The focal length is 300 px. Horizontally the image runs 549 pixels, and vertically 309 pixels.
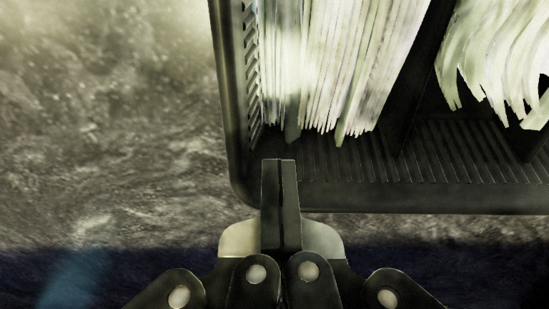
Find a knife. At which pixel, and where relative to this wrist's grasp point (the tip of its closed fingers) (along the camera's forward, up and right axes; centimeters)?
(291,111), offset (4.7, 3.2, 0.7)

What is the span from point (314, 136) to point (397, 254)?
8.60 inches

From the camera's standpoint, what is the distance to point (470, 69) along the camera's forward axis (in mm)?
135

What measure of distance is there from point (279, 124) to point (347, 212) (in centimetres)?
7.2

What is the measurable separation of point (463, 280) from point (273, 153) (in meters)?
0.344

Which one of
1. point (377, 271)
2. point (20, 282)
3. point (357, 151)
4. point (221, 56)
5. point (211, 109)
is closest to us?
point (377, 271)

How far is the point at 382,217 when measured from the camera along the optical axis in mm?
289

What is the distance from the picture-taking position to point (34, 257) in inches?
13.42

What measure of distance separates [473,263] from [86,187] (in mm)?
416

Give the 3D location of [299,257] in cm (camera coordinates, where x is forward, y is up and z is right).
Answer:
(7.6, -2.6, 0.6)

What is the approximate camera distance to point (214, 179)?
25.5 centimetres

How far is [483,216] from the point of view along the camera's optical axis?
0.945 ft

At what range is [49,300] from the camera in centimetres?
41.9

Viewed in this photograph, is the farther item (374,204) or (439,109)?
(439,109)

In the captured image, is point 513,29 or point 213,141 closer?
point 513,29

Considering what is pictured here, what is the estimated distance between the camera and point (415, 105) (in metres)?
0.160

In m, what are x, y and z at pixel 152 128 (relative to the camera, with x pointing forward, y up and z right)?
(0.218, 0.019, -0.089)

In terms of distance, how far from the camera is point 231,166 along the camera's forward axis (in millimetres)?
143
